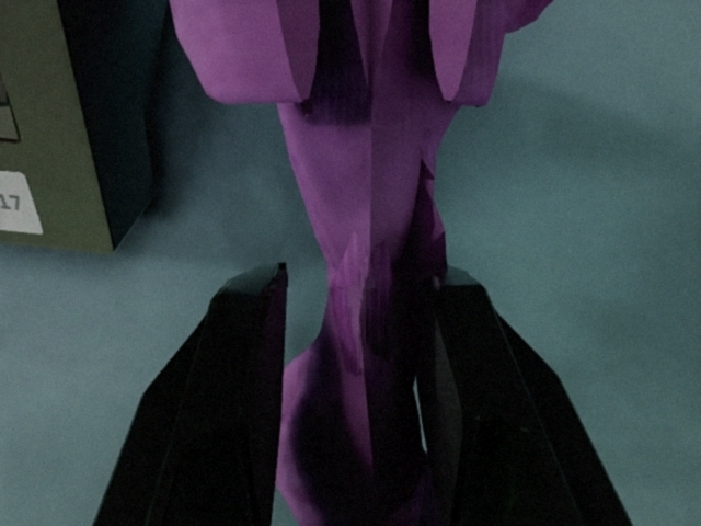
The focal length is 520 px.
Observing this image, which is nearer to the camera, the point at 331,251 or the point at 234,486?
the point at 234,486

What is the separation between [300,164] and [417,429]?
0.157 feet

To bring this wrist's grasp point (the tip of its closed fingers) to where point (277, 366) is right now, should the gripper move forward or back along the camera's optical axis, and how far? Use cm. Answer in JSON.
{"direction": "back", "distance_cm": 2.1}

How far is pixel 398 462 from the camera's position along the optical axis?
7.6cm

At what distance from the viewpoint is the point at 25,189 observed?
11.8 cm

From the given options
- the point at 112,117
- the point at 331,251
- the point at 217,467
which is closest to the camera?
the point at 217,467

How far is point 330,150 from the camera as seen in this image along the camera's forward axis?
0.070 metres

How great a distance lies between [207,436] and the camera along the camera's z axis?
0.056 meters

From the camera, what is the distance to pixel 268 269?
99mm

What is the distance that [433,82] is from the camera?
7.2 cm

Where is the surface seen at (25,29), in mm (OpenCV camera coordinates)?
(-61, -44, 97)

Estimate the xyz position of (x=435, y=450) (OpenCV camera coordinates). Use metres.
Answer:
(0.013, 0.028, 0.078)

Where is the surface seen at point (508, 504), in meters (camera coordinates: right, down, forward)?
(0.019, 0.029, 0.062)

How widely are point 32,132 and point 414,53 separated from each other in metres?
0.087

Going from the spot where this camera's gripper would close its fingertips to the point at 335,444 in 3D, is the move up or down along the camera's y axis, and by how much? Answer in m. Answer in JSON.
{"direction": "down", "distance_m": 0.025}

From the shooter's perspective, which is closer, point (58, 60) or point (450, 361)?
point (450, 361)

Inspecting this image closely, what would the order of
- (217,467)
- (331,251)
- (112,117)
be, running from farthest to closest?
(112,117) > (331,251) > (217,467)

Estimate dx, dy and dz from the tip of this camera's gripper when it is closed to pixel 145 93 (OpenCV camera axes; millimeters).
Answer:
(-59, -51, 40)

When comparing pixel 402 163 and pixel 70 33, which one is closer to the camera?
pixel 402 163

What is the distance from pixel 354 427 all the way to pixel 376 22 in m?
0.054

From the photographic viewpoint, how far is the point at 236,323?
2.83 inches

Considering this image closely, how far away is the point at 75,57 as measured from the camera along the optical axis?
0.101 metres

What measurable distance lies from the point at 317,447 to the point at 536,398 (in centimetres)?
3.5

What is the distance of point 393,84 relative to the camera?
6.6 centimetres

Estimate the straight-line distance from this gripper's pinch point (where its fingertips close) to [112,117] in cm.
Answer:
6.6

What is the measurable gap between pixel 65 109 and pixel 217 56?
2.45 inches

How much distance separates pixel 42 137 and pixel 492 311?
3.90 inches
